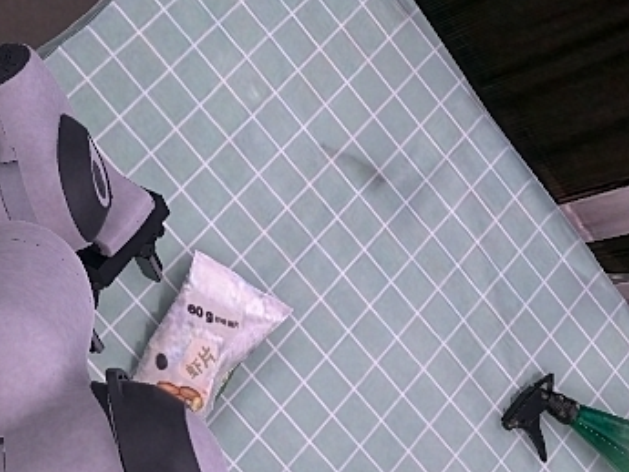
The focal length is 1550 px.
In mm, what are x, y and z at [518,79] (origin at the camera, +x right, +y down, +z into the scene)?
(280, -215, 2114)

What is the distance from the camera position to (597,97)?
1.993 meters

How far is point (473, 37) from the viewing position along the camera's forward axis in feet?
7.150

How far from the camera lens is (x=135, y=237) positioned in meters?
1.331

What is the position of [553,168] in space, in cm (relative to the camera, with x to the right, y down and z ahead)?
(32.2, -9.1, 208.4)

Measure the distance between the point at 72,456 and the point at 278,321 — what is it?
703 millimetres

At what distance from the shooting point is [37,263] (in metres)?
0.945

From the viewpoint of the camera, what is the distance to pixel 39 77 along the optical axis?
122.7 centimetres

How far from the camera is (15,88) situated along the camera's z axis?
1209mm

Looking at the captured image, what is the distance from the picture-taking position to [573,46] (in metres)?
2.013

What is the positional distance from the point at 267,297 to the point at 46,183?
41.0 centimetres

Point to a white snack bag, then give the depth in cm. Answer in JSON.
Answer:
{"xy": [228, 305], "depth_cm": 152.6}

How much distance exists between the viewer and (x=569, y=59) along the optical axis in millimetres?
2023
